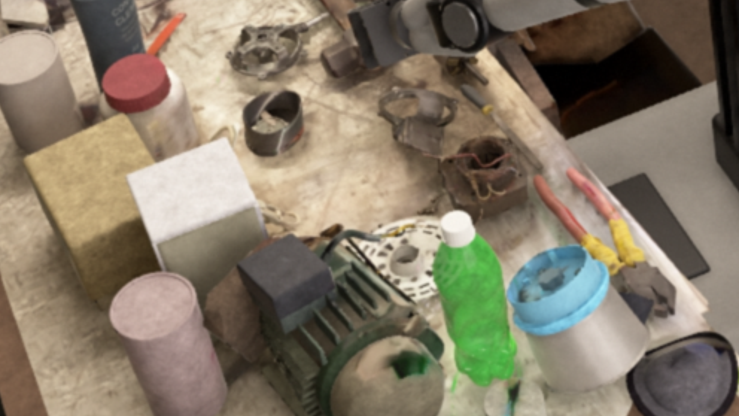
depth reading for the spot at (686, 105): 2.92 meters
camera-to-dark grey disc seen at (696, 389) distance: 2.10 meters
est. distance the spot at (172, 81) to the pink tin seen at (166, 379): 0.44 meters
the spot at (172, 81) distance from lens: 2.45 meters
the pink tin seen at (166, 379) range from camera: 2.15 meters
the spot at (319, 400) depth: 2.09 meters
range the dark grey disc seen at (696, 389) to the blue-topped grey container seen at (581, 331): 0.13 meters
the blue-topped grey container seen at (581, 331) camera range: 2.07 meters
